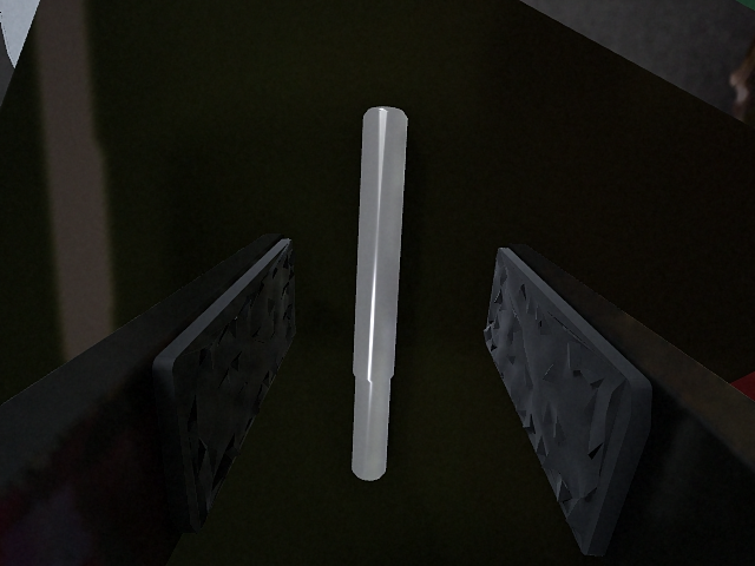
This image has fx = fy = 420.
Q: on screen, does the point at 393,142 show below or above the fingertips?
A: Above
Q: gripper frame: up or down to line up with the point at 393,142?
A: up
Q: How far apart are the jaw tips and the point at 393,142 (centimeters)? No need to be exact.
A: 3
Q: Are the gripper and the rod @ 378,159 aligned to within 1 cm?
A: No
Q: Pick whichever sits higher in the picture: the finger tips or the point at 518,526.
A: The finger tips
